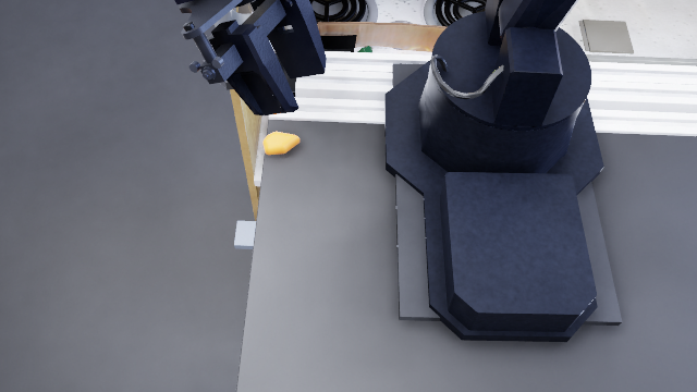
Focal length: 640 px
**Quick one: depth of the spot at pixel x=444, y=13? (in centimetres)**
Roughly 89.8 cm.

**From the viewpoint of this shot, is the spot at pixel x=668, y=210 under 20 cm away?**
no

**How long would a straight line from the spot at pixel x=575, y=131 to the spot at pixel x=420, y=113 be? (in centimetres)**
About 11.4 cm, straight-line.

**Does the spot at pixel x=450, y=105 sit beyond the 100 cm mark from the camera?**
no

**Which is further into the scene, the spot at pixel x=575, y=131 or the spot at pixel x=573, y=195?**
The farther one is the spot at pixel x=575, y=131.

